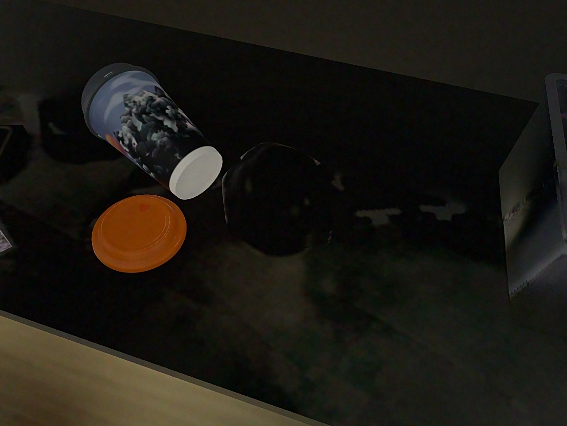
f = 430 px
Report the depth value at the blue cup at (131,123).
a) 0.424 meters
b) 0.146 meters
c) 0.208 meters
d) 0.297 meters
-> a) 0.424 meters
Estimate the real-world distance between the point at (212,171) and the orange lid at (161,227).
a) 0.406 meters
b) 0.240 meters
c) 0.084 meters
d) 0.142 meters
-> c) 0.084 meters
How far away does the point at (296,167) sit from the point where this was shot?
a) 0.401 meters
b) 0.232 meters
-> a) 0.401 meters
